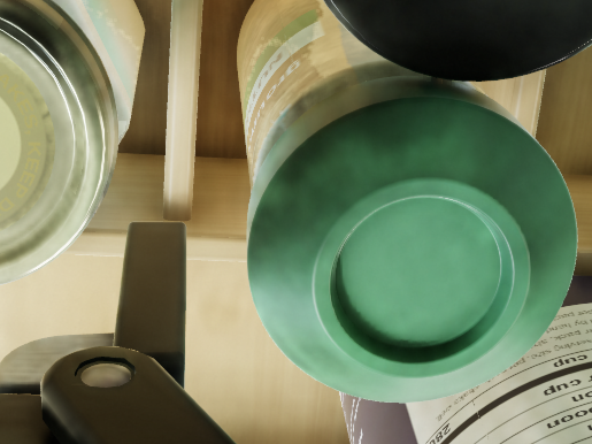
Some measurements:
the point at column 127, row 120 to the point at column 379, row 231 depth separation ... 4.8 cm.
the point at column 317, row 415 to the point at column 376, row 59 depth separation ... 11.9 cm.
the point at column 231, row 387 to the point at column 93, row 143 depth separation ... 10.7 cm.
